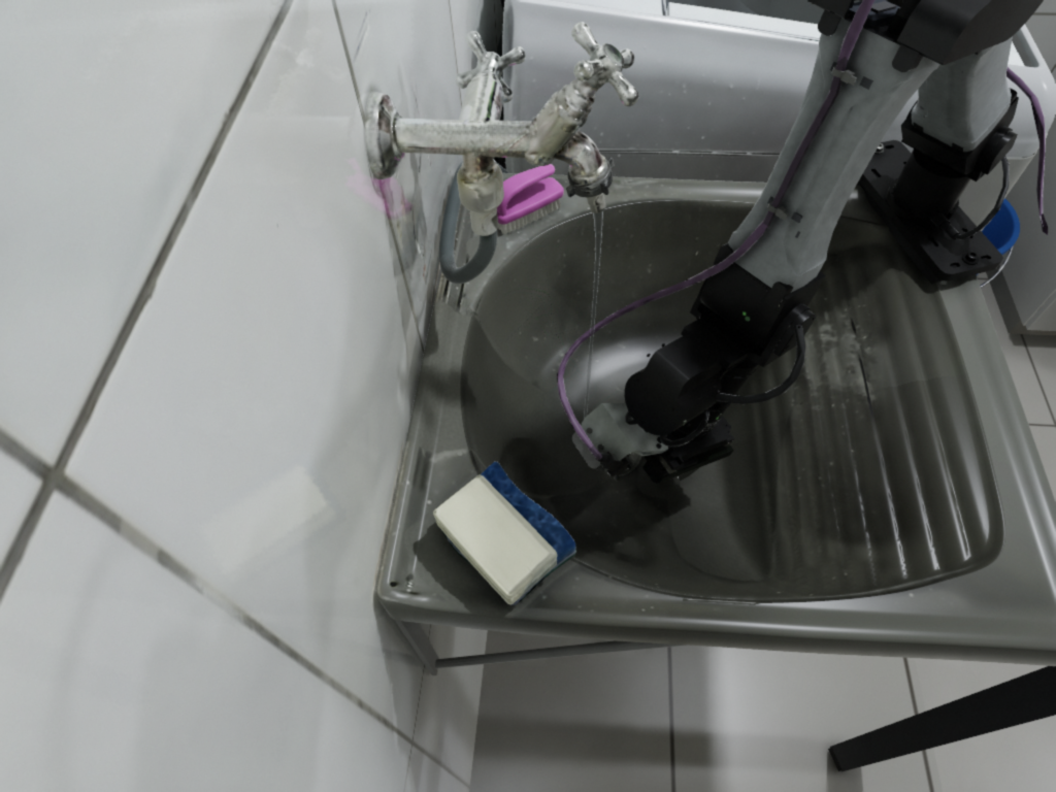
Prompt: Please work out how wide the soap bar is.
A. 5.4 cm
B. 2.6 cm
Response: A. 5.4 cm

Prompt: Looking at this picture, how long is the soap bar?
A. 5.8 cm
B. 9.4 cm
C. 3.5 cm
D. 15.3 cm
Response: B. 9.4 cm

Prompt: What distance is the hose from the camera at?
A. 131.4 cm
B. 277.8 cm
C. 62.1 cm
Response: C. 62.1 cm

